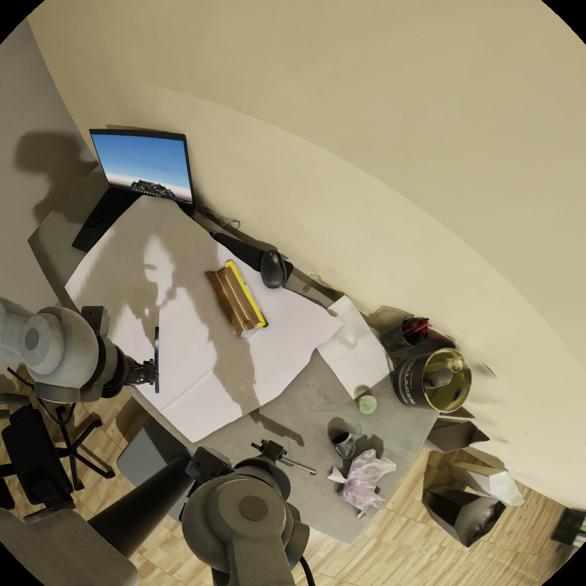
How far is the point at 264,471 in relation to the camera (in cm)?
26.7

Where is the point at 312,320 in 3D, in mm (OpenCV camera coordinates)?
(43, 62, 588)

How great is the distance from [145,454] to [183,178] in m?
1.163

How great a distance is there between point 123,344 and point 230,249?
35.7 centimetres

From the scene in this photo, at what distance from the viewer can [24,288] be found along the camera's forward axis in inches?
41.05

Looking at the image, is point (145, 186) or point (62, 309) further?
point (145, 186)

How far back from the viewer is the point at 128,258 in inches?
23.59

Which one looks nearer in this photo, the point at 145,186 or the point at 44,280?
the point at 145,186

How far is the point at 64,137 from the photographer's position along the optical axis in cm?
82.6

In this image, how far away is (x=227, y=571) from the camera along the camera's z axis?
117mm

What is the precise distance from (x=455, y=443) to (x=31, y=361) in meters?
0.990

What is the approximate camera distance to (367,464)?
18.53 inches

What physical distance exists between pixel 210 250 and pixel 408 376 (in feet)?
1.797

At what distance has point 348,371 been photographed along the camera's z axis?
0.572 meters

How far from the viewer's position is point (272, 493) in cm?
16.9

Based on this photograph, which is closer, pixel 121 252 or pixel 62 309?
pixel 62 309

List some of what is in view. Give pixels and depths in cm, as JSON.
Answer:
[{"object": "brown grooved slab", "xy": [226, 278], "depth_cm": 61.1}, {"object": "bin", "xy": [459, 515], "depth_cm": 80.5}, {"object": "black laptop", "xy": [124, 163], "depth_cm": 57.8}, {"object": "black office chair", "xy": [52, 472], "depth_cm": 65.0}]

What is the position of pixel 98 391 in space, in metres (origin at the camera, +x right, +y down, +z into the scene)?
(-0.249, 0.126, 0.258)
